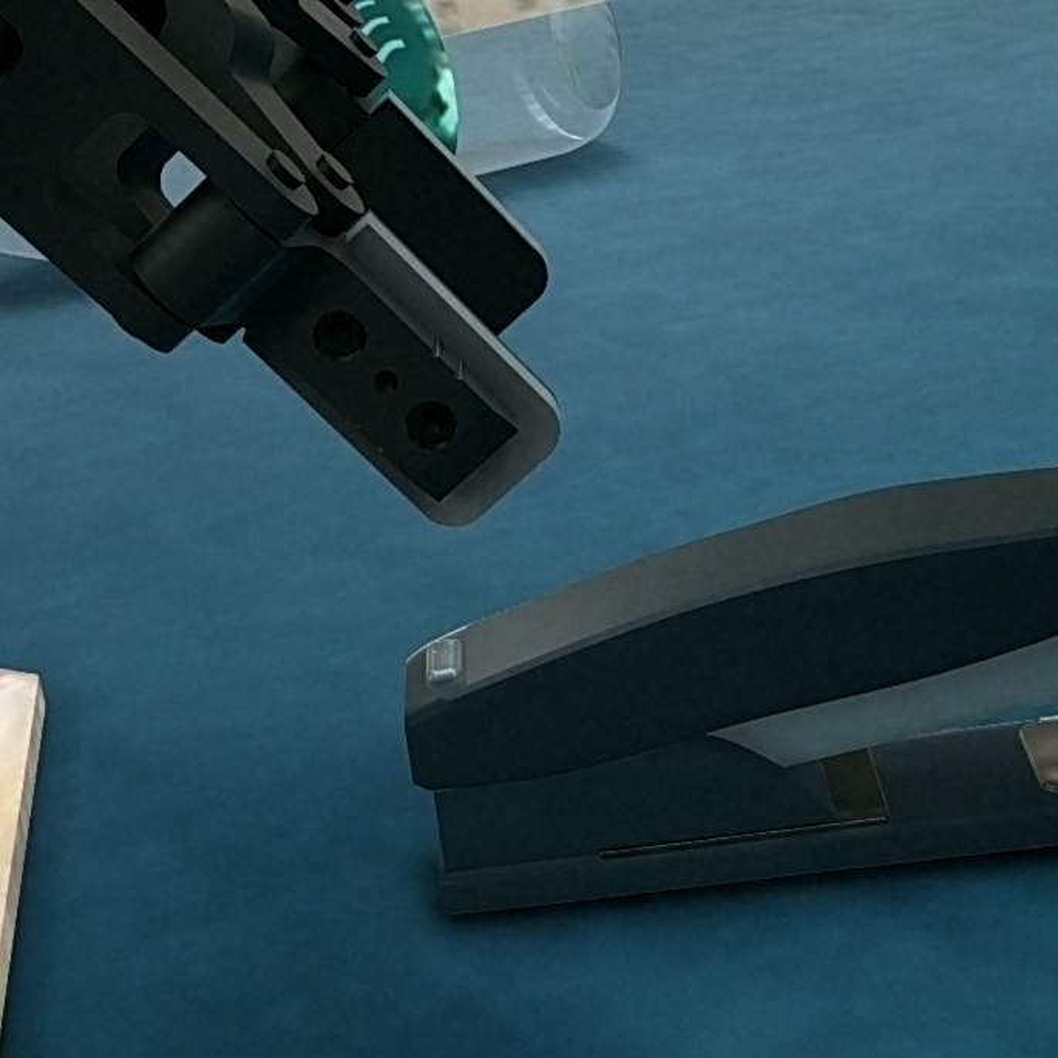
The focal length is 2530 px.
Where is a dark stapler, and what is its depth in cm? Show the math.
Position in the image: (720, 718)
Opposite edges: (787, 513), (828, 870)
Apparent size = √((828 − 787)² + (870 − 513)²) = 359 px
Physical size ≈ 5.4 cm
Depth = focal length × physical size ÷ apparent size = 2530 × 5.4 ÷ 359 = 38.1 cm
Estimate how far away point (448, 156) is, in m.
0.38
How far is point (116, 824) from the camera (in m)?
0.42
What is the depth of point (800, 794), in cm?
37.7
